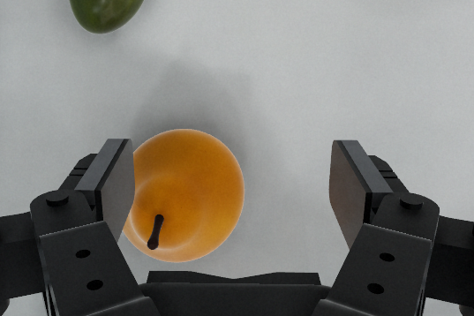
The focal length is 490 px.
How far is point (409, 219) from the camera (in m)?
0.10
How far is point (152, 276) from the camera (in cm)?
8.8
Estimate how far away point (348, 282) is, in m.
0.08
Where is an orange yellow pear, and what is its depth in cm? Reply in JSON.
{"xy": [192, 224], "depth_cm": 21.3}
